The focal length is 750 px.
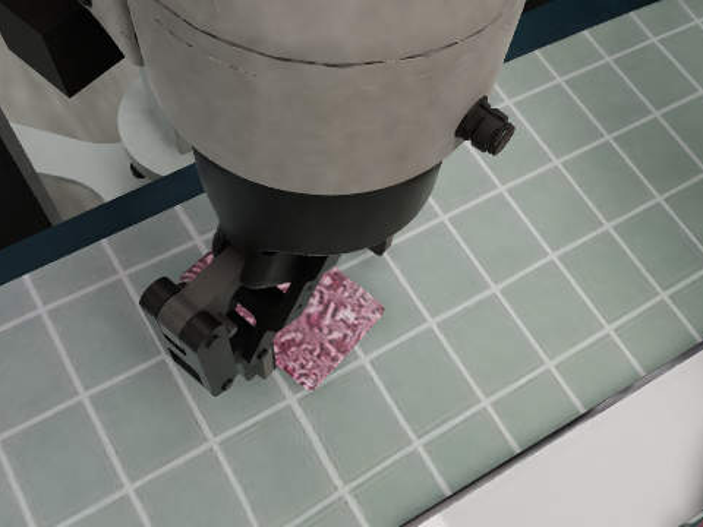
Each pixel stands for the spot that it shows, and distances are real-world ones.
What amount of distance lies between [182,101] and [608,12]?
0.384 m

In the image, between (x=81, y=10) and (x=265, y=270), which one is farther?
(x=265, y=270)

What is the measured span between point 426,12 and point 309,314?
24.5 centimetres

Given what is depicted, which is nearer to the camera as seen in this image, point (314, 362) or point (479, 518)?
point (479, 518)

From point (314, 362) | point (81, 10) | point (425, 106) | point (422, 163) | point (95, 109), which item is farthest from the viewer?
point (95, 109)

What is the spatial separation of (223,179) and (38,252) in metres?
0.205

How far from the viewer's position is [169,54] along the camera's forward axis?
0.147m

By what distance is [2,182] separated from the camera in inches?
21.31

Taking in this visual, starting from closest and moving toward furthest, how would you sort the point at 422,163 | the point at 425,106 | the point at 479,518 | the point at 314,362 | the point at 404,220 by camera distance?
the point at 425,106 < the point at 422,163 < the point at 404,220 < the point at 479,518 < the point at 314,362

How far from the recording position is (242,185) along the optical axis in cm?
19.1

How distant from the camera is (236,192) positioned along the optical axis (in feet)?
0.646

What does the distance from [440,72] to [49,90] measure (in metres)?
1.270

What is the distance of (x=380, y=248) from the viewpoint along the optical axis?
0.345 m

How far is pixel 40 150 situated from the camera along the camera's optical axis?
3.246 feet

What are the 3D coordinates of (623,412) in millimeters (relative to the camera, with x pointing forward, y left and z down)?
(345, -127, 70)

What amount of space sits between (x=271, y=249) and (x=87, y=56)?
7.2 cm

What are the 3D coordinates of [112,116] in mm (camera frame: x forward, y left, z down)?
(1259, 396, -244)

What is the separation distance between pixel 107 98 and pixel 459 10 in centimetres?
124.4

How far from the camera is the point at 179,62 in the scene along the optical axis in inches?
5.75

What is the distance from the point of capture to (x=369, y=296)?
36.4cm

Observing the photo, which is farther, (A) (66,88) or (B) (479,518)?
(B) (479,518)

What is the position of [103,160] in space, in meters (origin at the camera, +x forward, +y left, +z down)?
(0.990, 0.322, -0.134)

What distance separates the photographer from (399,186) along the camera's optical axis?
19.2 cm
